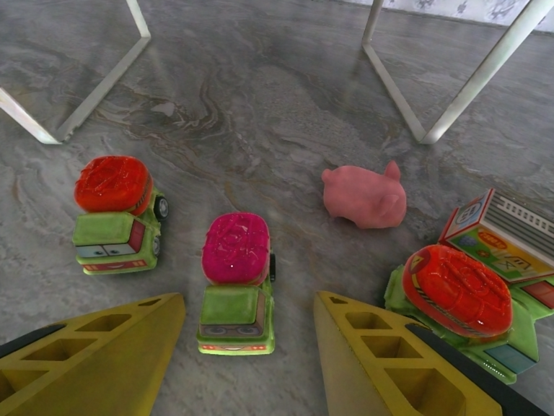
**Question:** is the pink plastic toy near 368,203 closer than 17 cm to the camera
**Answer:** Yes.

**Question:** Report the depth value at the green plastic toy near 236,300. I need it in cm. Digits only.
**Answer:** 6.6

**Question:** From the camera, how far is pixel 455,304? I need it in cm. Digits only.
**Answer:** 6.3

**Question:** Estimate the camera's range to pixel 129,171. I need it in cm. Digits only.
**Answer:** 8.9

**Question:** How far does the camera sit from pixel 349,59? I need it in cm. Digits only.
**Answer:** 24.3

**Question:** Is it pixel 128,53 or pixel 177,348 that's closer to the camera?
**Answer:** pixel 177,348

